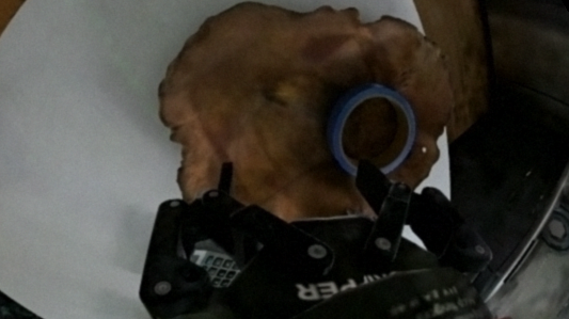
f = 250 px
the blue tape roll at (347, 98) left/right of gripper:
right
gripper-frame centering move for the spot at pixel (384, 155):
right by 12.1 cm, then down by 2.3 cm
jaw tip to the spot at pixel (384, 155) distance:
14.3 cm
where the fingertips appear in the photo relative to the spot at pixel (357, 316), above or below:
above
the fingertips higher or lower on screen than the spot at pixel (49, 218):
higher
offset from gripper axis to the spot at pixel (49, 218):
left by 26.8 cm, then down by 6.4 cm
